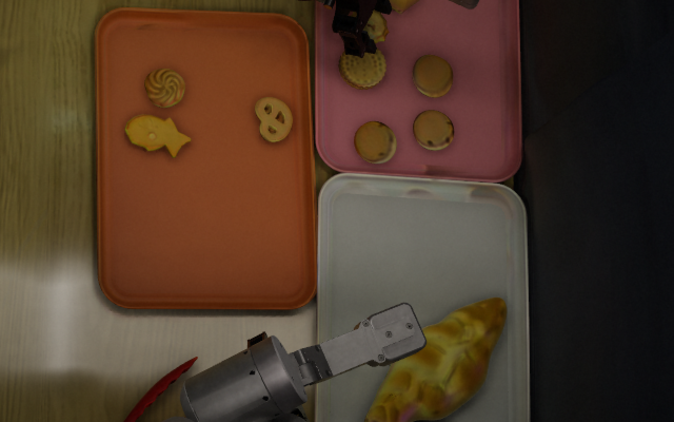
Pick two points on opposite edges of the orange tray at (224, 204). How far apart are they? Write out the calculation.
True size ~ 30.2 cm
Opposite edges: (204, 10), (208, 308)
Apparent size = sqrt((208 - 204)**2 + (308 - 10)**2) = 298 px
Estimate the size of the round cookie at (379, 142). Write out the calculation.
True size ~ 4.4 cm
Opposite edges: (353, 142), (397, 142)
Apparent size = 397 - 353 = 44 px
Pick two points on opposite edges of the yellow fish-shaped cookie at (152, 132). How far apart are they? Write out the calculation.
True size ~ 6.5 cm
Opposite edges: (125, 125), (189, 142)
Apparent size = sqrt((189 - 125)**2 + (142 - 125)**2) = 66 px
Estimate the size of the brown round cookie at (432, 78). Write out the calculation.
True size ~ 4.6 cm
Opposite edges: (432, 54), (432, 98)
Apparent size = 98 - 54 = 44 px
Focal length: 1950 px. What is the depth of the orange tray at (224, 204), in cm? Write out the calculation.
Distance from the camera = focal length * true size / apparent size = 1950 * 30.2 / 298 = 197.6 cm
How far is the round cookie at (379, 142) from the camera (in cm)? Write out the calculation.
Distance from the camera = focal length * true size / apparent size = 1950 * 4.4 / 44 = 195.0 cm
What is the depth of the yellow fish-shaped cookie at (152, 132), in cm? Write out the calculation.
Distance from the camera = focal length * true size / apparent size = 1950 * 6.5 / 66 = 192.0 cm
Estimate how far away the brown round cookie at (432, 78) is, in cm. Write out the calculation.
Distance from the camera = focal length * true size / apparent size = 1950 * 4.6 / 44 = 203.9 cm
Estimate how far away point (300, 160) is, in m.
1.94
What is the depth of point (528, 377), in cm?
192.9
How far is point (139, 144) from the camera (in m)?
1.90
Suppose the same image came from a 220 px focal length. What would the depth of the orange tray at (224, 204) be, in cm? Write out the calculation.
Distance from the camera = focal length * true size / apparent size = 220 * 30.2 / 298 = 22.3 cm
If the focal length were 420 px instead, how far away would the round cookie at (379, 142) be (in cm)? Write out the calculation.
Distance from the camera = focal length * true size / apparent size = 420 * 4.4 / 44 = 42.0 cm
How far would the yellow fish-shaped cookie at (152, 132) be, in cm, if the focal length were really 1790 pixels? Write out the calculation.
Distance from the camera = focal length * true size / apparent size = 1790 * 6.5 / 66 = 176.3 cm
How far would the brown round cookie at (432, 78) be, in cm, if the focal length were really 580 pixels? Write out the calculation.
Distance from the camera = focal length * true size / apparent size = 580 * 4.6 / 44 = 60.6 cm
